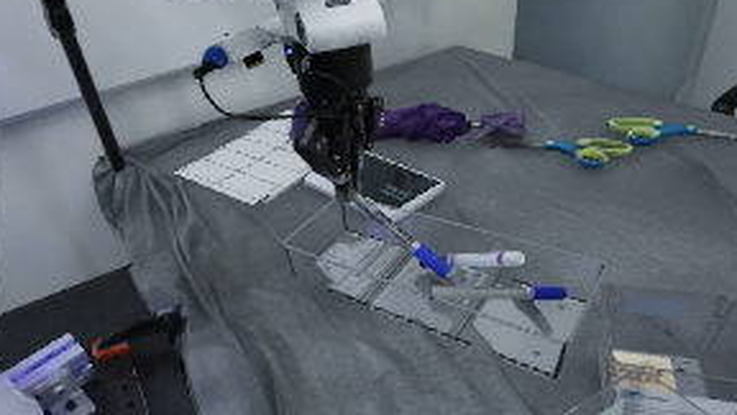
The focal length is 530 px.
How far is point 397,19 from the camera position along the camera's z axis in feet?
4.220

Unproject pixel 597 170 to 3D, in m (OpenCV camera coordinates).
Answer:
(0.331, -0.050, 0.823)

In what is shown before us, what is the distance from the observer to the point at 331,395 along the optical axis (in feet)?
1.642

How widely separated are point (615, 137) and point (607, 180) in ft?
0.473

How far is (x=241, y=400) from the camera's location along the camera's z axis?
0.480 meters

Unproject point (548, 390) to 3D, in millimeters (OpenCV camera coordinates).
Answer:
(164, 171, 494)

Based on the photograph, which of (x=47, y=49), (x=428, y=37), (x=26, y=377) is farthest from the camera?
(x=428, y=37)

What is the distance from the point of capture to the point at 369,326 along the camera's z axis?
57.8cm

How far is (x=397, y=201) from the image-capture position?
0.763m

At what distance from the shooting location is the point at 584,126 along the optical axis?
0.948 metres

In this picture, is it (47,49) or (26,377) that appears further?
(47,49)

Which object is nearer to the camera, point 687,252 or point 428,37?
point 687,252

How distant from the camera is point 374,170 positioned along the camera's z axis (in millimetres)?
847

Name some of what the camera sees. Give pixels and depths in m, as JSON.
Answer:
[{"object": "purple folded umbrella", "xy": [433, 113], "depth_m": 0.926}, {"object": "white label sheets", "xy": [244, 157], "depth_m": 0.962}, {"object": "marker", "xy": [482, 293], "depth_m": 0.538}]

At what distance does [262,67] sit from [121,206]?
18.21 inches

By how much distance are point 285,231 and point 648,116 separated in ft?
2.136

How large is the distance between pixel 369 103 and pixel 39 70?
0.699 meters

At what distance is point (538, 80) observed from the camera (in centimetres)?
114.6
